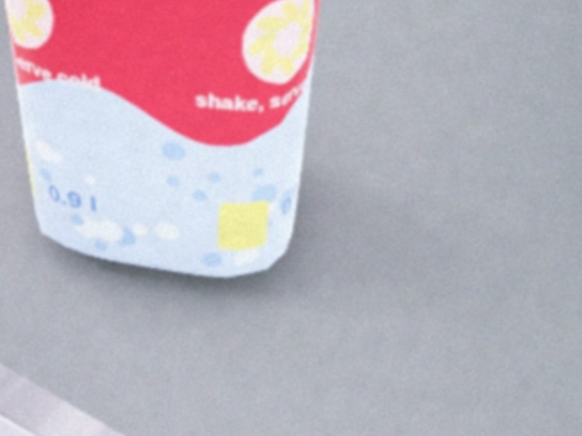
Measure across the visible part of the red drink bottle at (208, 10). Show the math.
Physical size ≈ 7.9 cm
Edges: (7, 10), (319, 10)
Apparent size = 319 - 7 = 312 px
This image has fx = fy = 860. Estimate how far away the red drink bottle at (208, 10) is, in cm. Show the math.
Distance = focal length · physical size / apparent size = 860 · 7.9 / 312 = 21.8 cm
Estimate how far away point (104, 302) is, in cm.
26.8
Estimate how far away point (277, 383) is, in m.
0.251
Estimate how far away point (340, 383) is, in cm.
25.3
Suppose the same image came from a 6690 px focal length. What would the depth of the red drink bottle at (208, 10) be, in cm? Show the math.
Distance = focal length · physical size / apparent size = 6690 · 7.9 / 312 = 169.4 cm
